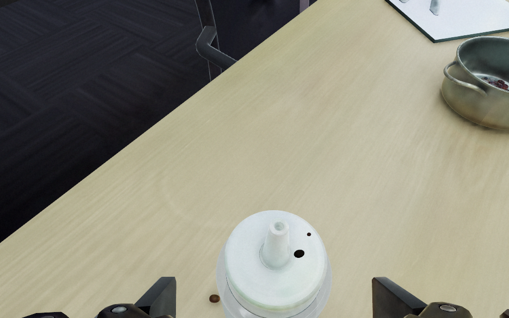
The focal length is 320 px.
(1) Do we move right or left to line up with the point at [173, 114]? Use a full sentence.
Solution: From the hand's current position, the point at [173, 114] is to the left.
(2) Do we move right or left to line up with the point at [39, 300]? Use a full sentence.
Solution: From the hand's current position, the point at [39, 300] is to the left.
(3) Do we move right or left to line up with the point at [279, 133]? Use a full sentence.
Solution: From the hand's current position, the point at [279, 133] is to the right.
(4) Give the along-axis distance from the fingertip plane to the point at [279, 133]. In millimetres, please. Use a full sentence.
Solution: Looking down the gripper's axis, the fingertips are behind the point at [279, 133] by 214 millimetres.
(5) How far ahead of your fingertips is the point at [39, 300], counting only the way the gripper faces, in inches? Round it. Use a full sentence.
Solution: Along the gripper's pointing direction, the point at [39, 300] lies ahead of the fingertips by 4 inches.
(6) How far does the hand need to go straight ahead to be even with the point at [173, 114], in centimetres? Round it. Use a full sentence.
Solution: Measured along the approach axis, the fingertips are short of the point at [173, 114] by 23 centimetres.
